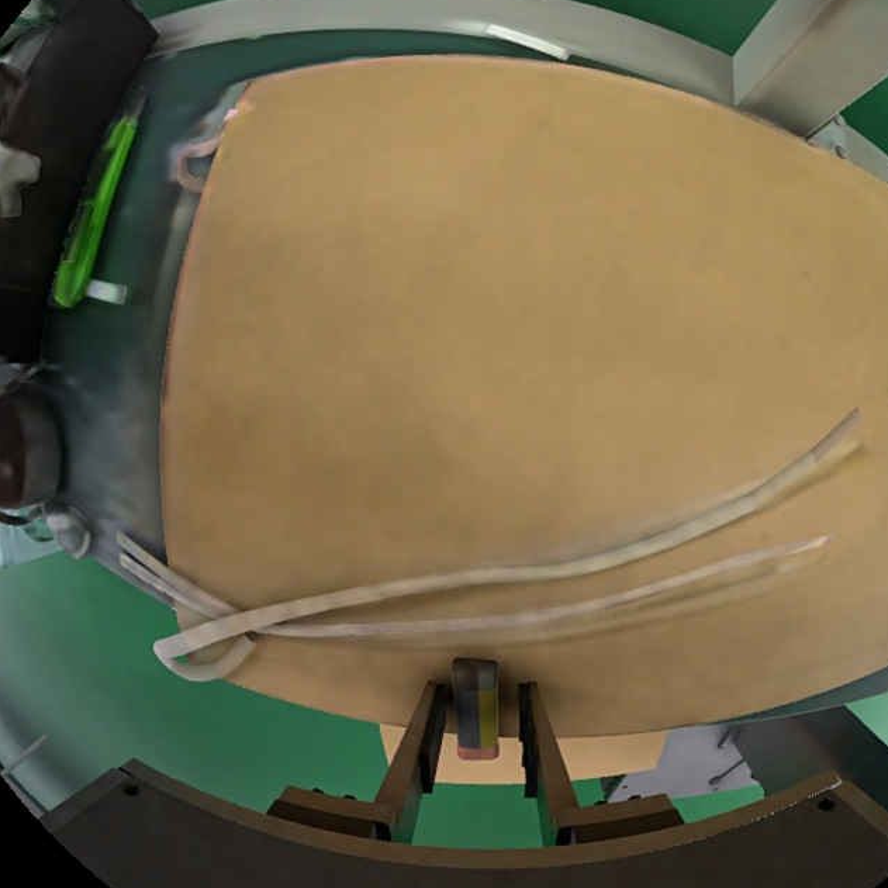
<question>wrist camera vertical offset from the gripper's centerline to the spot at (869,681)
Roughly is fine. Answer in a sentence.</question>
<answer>Aligning the fingers with the spot at (869,681), as seen in the wrist camera, takes a vertical move of 6 cm down.</answer>
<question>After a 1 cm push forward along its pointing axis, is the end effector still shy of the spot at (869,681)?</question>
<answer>yes</answer>
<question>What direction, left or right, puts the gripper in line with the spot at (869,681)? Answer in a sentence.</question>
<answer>From the hand's current position, the spot at (869,681) is to the right.</answer>
